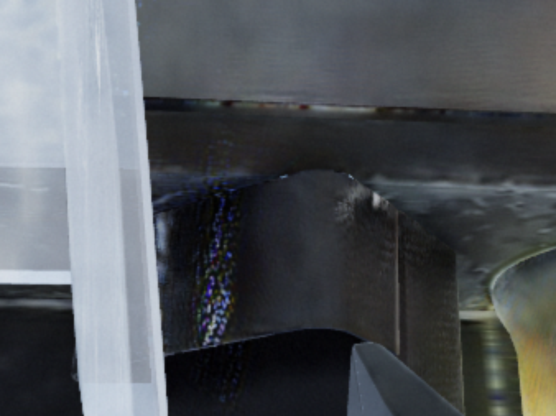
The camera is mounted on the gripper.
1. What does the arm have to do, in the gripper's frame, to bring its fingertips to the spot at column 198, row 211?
0.8 centimeters to the right, then 7.8 centimeters down, then 16.0 centimeters forward.
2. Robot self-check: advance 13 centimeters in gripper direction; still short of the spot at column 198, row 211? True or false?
True.
